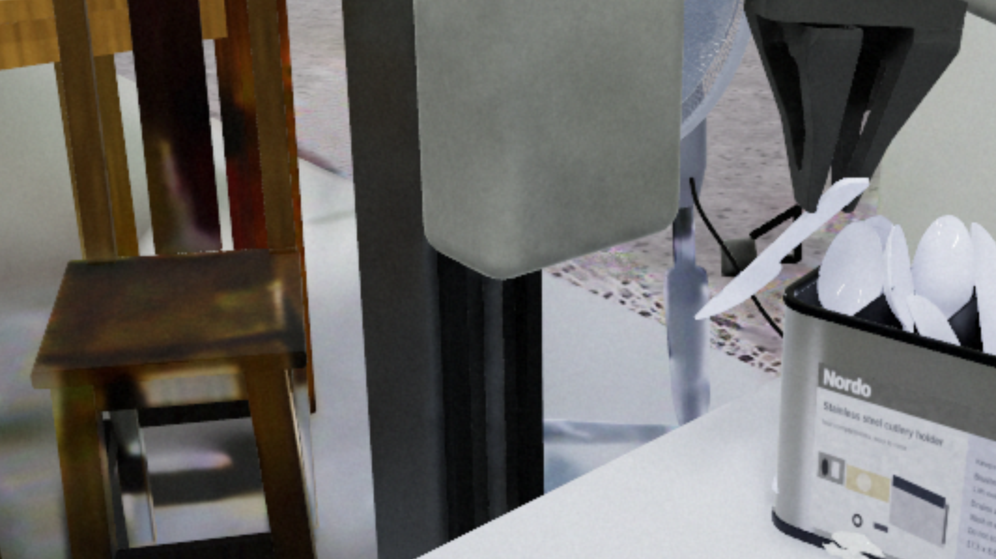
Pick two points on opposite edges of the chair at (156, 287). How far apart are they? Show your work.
Physical size ~ 28.9 cm
Edge pixels: (58, 295), (300, 277)
Apparent size = sqrt((300 - 58)**2 + (295 - 277)**2) = 243 px
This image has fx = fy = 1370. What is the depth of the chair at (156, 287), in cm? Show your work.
Depth = focal length * physical size / apparent size = 1370 * 28.9 / 243 = 162.9 cm
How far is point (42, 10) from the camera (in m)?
1.801
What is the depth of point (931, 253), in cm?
70.7
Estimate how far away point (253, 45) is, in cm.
175.8
